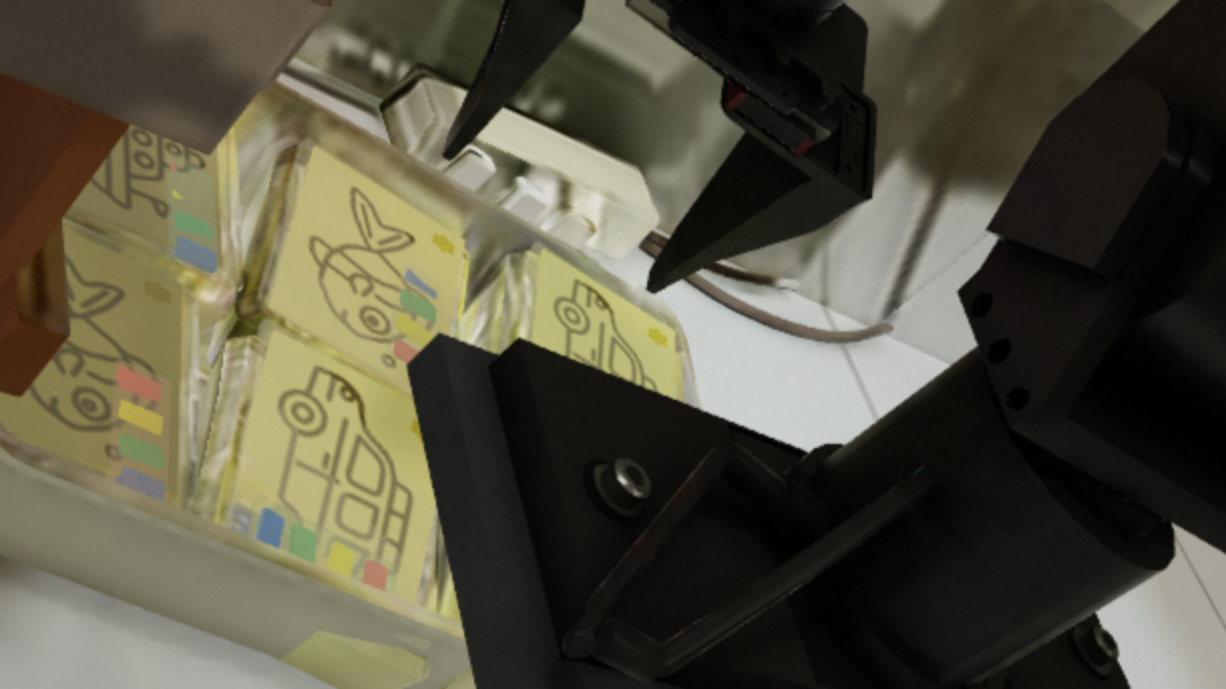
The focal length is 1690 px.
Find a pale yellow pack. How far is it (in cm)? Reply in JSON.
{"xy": [336, 280], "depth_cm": 72.6}
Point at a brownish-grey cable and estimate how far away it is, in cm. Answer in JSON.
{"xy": [883, 330], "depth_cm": 120.9}
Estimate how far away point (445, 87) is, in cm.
92.5
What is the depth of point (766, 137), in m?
0.539
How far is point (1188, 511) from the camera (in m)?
0.356
